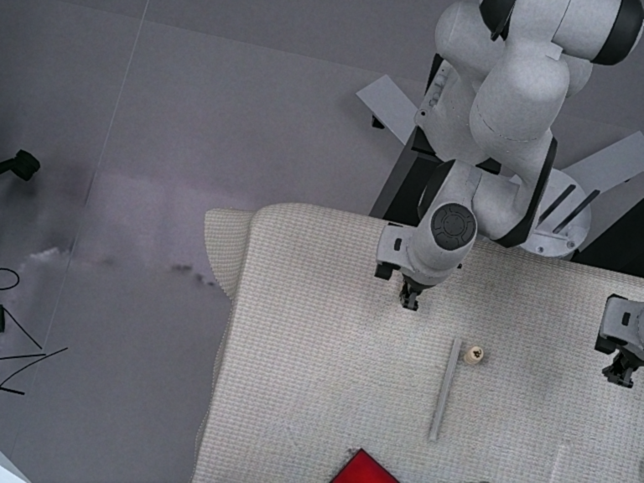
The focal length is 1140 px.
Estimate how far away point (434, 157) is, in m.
2.130
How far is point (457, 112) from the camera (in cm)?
199.0
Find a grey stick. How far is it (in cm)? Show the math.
Position in the image: (450, 374)
Opposite edges: (432, 440), (458, 338)
Span in the image = √((458 − 432)² + (440 − 338)²) = 105 px
True span ≈ 18.6 cm
Depth = focal length × true span / span in the image = 1140 × 18.6 / 105 = 201.9 cm
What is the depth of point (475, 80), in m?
1.847
